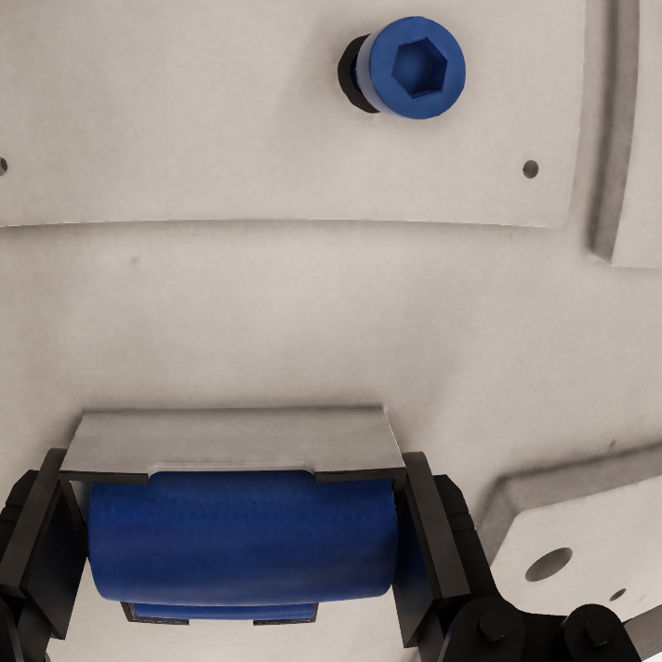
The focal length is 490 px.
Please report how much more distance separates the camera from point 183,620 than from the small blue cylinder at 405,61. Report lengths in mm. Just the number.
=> 64
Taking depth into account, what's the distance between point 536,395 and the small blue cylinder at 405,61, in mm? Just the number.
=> 89
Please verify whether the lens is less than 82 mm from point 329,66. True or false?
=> true
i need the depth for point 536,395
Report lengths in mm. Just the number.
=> 115
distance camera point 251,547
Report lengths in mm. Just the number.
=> 81
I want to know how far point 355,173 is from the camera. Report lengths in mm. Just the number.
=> 74
